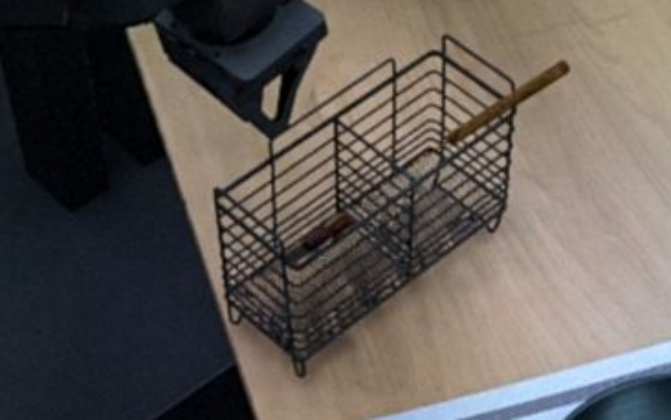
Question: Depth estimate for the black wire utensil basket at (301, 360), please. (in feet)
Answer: 3.9 feet

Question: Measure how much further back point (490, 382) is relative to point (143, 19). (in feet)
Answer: 0.8 feet

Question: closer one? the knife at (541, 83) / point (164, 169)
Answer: the knife at (541, 83)

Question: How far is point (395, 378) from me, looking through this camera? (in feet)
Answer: 4.0 feet

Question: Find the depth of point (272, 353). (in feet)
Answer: 4.1 feet

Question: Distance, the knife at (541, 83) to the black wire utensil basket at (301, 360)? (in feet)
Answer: 0.8 feet

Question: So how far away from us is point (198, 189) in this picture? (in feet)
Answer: 4.4 feet

